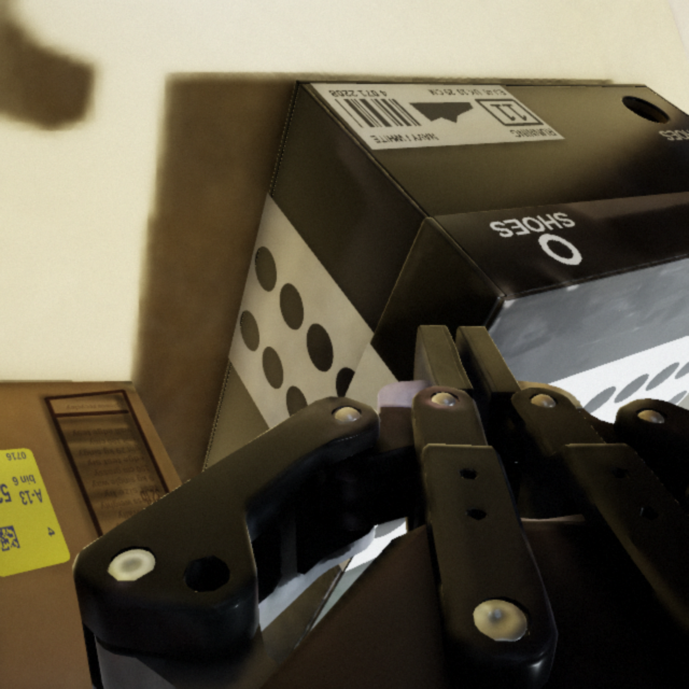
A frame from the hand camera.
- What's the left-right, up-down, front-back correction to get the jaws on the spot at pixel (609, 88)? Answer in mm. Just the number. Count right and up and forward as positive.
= (115, 52, 210)
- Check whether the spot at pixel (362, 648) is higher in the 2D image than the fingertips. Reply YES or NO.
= NO
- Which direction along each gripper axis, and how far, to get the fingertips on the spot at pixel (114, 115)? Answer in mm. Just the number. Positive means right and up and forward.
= (-100, 52, 84)
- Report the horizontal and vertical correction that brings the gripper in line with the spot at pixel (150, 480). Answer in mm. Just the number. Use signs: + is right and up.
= (-106, -95)
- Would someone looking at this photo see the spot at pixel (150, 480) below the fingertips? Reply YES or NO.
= YES
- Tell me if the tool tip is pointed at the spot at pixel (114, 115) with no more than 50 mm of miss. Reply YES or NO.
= NO
